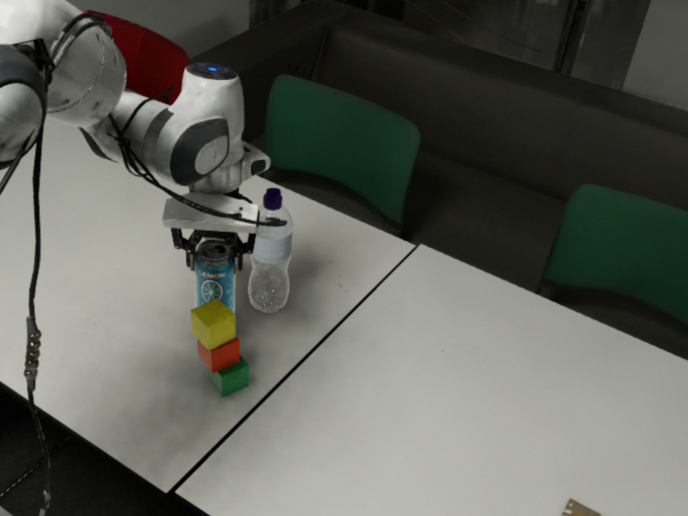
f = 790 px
depth of the red cube near (x=219, y=355)
1.23 metres
The green cube near (x=233, y=381): less than 2.2 metres from camera?
Yes
Tell me: the green chair near (x=649, y=250) or the yellow cube near (x=211, y=323), which is nearer the camera?
The yellow cube
Say the depth of the surface at (x=302, y=268).
1.55 metres
